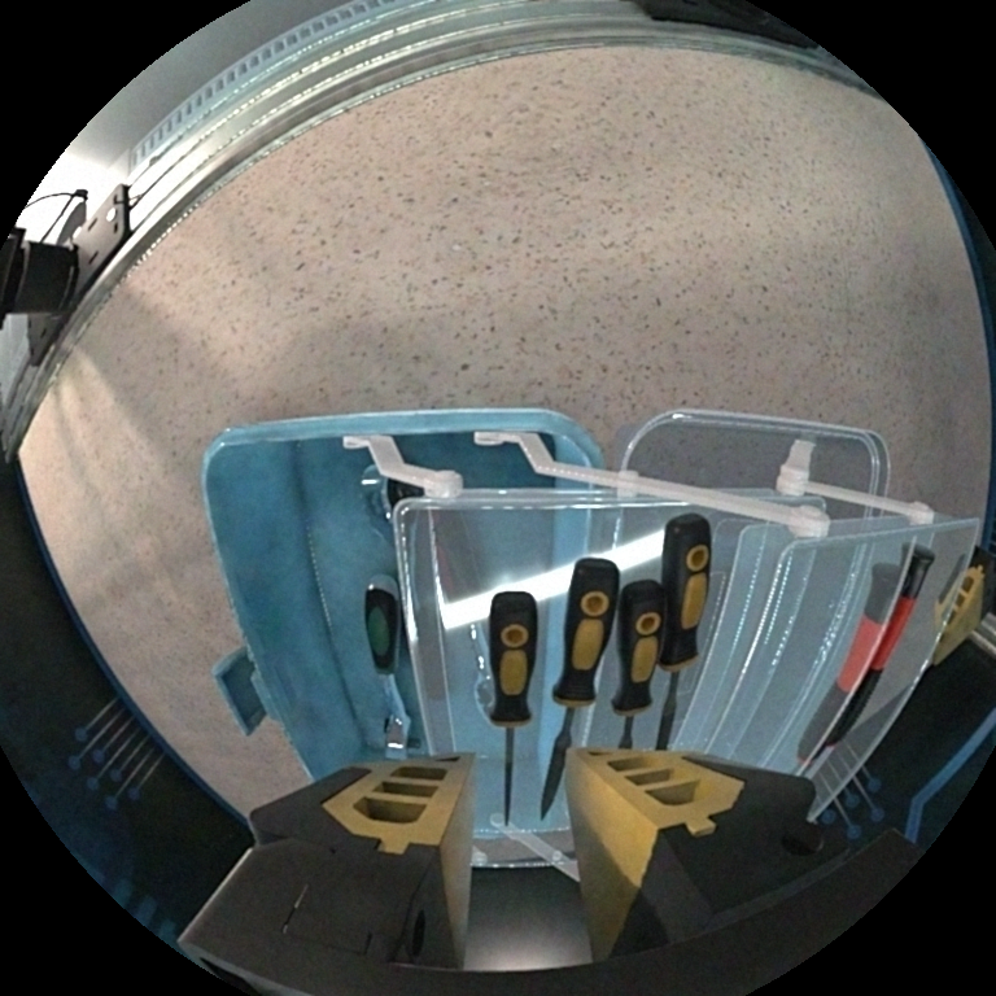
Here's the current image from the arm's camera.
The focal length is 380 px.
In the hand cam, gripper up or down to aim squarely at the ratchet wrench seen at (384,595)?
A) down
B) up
B
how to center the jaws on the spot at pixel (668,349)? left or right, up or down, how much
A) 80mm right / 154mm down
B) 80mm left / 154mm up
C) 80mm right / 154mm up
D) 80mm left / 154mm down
C
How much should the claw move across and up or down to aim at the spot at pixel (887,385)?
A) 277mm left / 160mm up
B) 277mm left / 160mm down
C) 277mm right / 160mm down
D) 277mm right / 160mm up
D
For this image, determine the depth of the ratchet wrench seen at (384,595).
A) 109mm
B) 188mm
B
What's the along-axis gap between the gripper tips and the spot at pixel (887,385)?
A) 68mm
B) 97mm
A
